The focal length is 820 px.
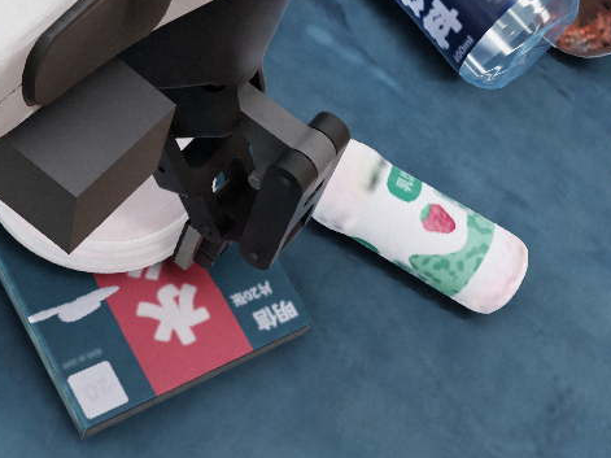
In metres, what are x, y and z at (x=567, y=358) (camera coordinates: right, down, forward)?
(0.123, 0.061, 0.376)

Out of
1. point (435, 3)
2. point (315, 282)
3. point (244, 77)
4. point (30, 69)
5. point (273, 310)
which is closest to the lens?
point (30, 69)

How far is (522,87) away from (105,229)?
251 mm

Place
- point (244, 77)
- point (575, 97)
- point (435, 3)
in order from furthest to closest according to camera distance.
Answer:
point (575, 97) > point (435, 3) > point (244, 77)

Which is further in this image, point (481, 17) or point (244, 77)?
point (481, 17)

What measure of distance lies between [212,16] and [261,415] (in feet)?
0.618

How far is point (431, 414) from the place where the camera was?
1.129 ft

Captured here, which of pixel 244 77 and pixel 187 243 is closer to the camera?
pixel 244 77

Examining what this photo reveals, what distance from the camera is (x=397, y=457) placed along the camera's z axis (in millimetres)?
332

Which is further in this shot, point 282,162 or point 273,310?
point 273,310

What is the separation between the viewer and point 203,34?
18.2 cm

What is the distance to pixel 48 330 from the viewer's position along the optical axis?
0.295 meters

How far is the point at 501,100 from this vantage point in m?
0.429

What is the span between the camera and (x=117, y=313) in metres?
0.305

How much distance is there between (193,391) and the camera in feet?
1.046

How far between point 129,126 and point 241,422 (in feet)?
0.659

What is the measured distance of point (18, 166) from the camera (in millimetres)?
138

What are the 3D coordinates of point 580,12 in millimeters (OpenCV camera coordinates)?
(145, -115, 428)

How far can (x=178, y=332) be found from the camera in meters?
0.308

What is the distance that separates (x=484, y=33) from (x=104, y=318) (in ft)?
0.691

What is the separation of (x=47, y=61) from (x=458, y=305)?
27.7cm

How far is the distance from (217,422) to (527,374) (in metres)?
0.144

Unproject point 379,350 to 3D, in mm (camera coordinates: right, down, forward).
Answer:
(32, 52, 349)
